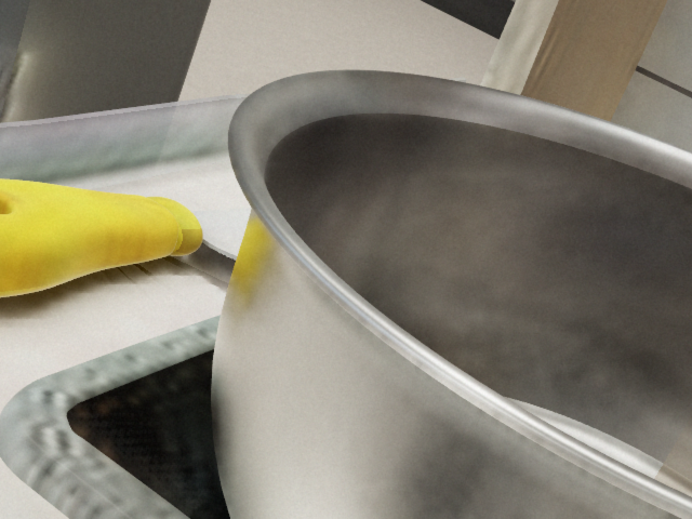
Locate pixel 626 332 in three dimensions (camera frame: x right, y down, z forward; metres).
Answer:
(0.045, 0.012, 0.203)

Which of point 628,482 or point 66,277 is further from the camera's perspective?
point 66,277

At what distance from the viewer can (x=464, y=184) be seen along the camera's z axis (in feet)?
0.622

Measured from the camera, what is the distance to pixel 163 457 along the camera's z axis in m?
0.164

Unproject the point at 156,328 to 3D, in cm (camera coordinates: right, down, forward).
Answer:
(-3.0, 1.1, 20.2)

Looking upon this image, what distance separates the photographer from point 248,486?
0.419 feet

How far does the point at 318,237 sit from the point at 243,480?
55 millimetres

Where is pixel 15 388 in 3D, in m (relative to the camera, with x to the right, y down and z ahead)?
(-0.046, 0.018, 0.174)

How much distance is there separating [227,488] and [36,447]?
0.034 m

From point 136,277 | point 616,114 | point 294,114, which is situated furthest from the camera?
point 616,114

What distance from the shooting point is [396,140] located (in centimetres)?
17.8

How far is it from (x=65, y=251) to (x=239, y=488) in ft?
0.243

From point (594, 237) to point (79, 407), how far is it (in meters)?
0.084

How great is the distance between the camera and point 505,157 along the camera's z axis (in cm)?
19.0

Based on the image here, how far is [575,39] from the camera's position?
0.958ft

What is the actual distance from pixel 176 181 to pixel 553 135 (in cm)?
9.4

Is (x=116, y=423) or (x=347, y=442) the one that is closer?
(x=347, y=442)

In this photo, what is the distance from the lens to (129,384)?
17.7 centimetres

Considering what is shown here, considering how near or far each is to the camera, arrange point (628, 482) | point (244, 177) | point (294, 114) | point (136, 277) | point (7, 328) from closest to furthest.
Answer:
point (628, 482)
point (244, 177)
point (294, 114)
point (7, 328)
point (136, 277)

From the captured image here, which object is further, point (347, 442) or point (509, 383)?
point (509, 383)

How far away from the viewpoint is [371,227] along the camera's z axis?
0.605 ft

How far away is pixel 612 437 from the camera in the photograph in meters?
0.202

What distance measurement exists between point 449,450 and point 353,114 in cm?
7.2
